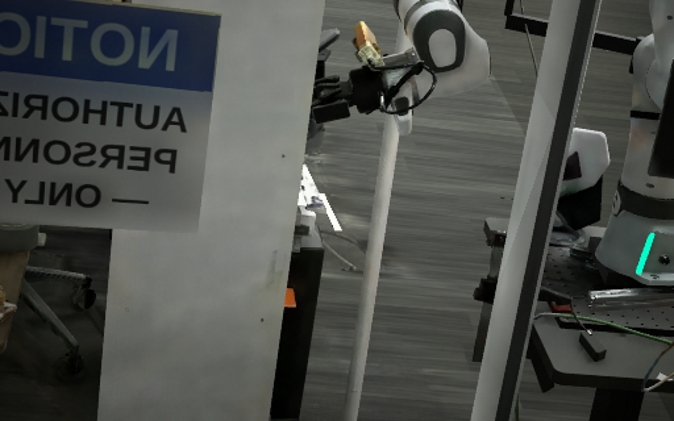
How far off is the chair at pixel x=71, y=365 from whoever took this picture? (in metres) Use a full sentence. The range from the camera to the chair at pixel x=71, y=365 is 3.78 m.
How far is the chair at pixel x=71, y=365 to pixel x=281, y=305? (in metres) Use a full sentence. Taking depth into account, the chair at pixel x=71, y=365 and pixel x=281, y=305 are 1.40 m apart.
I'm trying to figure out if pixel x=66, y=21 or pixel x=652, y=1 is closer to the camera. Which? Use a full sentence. In the depth comparison of pixel x=66, y=21 and pixel x=652, y=1, the closer one is pixel x=66, y=21.
